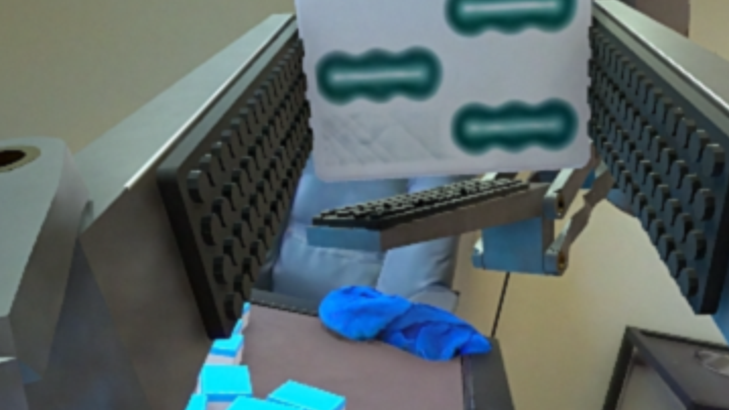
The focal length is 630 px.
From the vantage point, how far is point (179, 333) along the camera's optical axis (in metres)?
0.06

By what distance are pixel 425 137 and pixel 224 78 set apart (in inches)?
1.62

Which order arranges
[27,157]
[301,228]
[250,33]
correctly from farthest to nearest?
[301,228], [250,33], [27,157]

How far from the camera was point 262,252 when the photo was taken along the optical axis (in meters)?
0.08

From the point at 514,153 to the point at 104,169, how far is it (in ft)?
0.24

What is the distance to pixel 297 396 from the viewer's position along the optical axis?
47.8cm

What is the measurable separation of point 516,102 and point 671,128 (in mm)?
46

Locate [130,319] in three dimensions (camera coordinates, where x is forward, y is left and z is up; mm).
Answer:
(55, 19, -10)

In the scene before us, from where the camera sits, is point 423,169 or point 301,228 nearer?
point 423,169

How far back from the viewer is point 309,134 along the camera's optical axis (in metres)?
0.12

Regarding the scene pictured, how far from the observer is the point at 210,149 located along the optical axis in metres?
0.07

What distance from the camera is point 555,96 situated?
4.42 inches

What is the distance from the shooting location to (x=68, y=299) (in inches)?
1.98

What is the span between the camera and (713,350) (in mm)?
1527

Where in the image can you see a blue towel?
(431,333)

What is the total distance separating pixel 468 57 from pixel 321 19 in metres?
0.03

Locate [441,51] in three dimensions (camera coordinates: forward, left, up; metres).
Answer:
(0.114, -0.014, 0.026)
